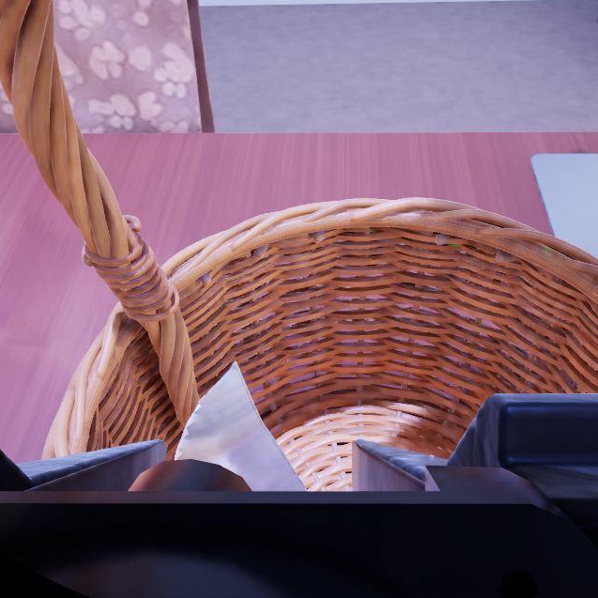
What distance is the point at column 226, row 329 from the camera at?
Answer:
24.3 centimetres
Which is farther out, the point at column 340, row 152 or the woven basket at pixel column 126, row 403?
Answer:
the point at column 340, row 152
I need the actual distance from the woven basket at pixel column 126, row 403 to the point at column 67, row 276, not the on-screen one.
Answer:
18.1 centimetres
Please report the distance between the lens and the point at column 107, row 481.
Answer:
10.5 centimetres
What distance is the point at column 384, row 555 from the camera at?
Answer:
4.0 centimetres
